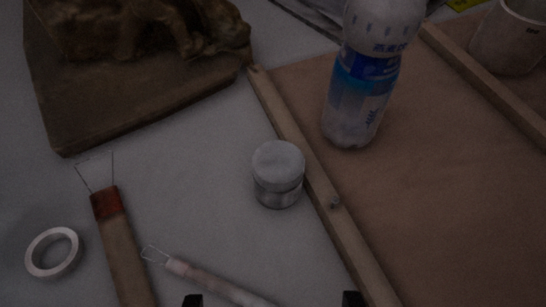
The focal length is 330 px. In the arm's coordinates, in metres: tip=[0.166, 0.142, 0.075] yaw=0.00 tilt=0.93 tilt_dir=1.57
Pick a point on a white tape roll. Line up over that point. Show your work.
White tape roll: at (33, 268)
Where the gripper would land: below the image
Error right in the image ≈ -0.205 m
Error up in the image ≈ 0.054 m
Image right, in the arm's axes = (cos(yaw), sin(yaw)) = (cos(0.00), sin(0.00)) = (1.000, 0.000)
Image up, in the arm's axes = (-sin(yaw), cos(yaw)) = (0.000, 1.000)
Move = error right × image right + error up × image up = -0.205 × (1.000, 0.000) + 0.054 × (0.000, 1.000) = (-0.205, 0.054) m
New position = tip + move = (0.166, 0.142) + (-0.205, 0.054) = (-0.039, 0.196) m
Length of the move = √((-0.205)² + 0.054²) = 0.212 m
Already lined up (within 0.02 m)? 0.212 ≥ 0.02, so no
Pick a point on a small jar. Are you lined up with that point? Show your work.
Small jar: at (273, 200)
Where the gripper would land: below the image
Error right in the image ≈ 0.005 m
Error up in the image ≈ 0.112 m
Image right, in the arm's axes = (cos(yaw), sin(yaw)) = (cos(0.00), sin(0.00)) = (1.000, 0.000)
Image up, in the arm's axes = (-sin(yaw), cos(yaw)) = (0.000, 1.000)
Move = error right × image right + error up × image up = 0.005 × (1.000, 0.000) + 0.112 × (0.000, 1.000) = (0.005, 0.112) m
New position = tip + move = (0.166, 0.142) + (0.005, 0.112) = (0.171, 0.254) m
Length of the move = √(0.005² + 0.112²) = 0.112 m
Lined up (within 0.02 m)? 0.112 ≥ 0.02, so no
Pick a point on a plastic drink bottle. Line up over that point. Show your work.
Plastic drink bottle: at (372, 59)
Where the gripper would land: below the image
Error right in the image ≈ 0.087 m
Error up in the image ≈ 0.188 m
Image right, in the arm's axes = (cos(yaw), sin(yaw)) = (cos(0.00), sin(0.00)) = (1.000, 0.000)
Image up, in the arm's axes = (-sin(yaw), cos(yaw)) = (0.000, 1.000)
Move = error right × image right + error up × image up = 0.087 × (1.000, 0.000) + 0.188 × (0.000, 1.000) = (0.087, 0.188) m
New position = tip + move = (0.166, 0.142) + (0.087, 0.188) = (0.253, 0.330) m
Length of the move = √(0.087² + 0.188²) = 0.207 m
Already lined up (within 0.02 m)? 0.207 ≥ 0.02, so no
